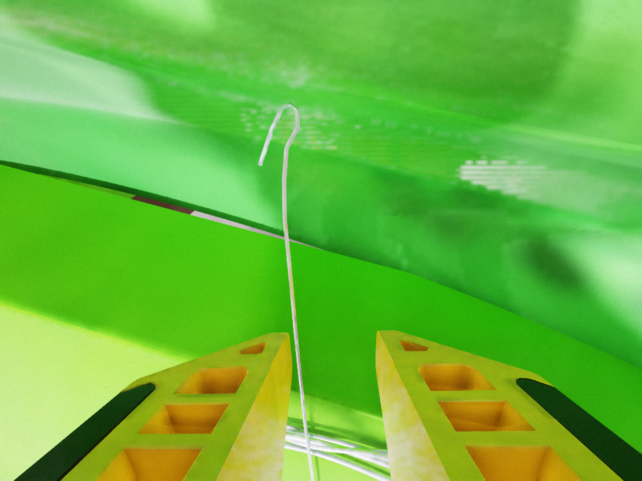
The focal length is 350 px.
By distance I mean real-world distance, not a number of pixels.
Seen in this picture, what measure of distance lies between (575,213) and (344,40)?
141mm

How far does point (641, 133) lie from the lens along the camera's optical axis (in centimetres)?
7.2

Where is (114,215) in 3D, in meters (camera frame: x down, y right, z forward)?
(-0.014, -0.115, 0.195)

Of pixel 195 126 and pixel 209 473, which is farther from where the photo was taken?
pixel 195 126

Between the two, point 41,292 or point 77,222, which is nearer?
point 41,292

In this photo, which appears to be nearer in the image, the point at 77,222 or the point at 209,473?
the point at 209,473

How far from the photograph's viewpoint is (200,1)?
60mm

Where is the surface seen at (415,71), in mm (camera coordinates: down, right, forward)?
(-31, 17, 65)

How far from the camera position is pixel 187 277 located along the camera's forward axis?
0.540 feet

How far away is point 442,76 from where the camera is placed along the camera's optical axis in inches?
2.56

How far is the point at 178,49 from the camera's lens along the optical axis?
7.1cm

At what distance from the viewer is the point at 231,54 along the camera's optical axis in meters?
0.069

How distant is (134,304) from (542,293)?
190 mm

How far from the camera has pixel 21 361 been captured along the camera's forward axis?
0.153 meters

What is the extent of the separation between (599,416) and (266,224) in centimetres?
18.0

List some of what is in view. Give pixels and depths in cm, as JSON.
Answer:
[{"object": "light grey wire coil", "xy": [360, 454], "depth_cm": 12.3}, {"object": "long thin wire", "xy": [267, 144], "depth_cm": 8.8}]

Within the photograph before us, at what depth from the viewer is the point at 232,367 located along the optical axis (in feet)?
0.234

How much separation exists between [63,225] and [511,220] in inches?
8.71
